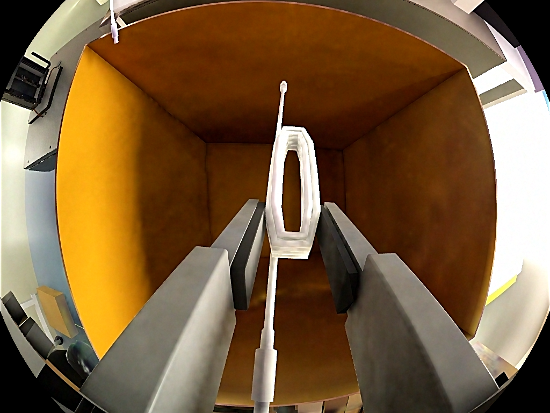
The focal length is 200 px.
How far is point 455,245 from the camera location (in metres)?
0.211

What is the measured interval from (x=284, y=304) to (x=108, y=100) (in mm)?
455

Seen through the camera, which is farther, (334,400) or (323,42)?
(334,400)

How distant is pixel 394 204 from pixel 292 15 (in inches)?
15.49

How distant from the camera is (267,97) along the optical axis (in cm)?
34.2

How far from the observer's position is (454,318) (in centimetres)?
18.6

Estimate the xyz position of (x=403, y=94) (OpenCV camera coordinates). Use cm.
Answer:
(21.9, -19.0, 25.9)

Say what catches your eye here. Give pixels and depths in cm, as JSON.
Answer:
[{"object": "white hank", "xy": [291, 241], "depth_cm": 6.4}]

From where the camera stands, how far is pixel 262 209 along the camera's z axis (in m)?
0.071

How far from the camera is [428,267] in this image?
0.270 m

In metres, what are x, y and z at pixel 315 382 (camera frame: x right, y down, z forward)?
(0.044, 0.193, 0.160)

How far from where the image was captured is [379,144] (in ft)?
1.409

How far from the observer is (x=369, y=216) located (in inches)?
20.32

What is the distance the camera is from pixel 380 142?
0.423 meters

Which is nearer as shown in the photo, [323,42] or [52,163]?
[323,42]

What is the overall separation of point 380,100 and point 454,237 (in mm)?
264

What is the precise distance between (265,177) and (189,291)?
67.7 centimetres
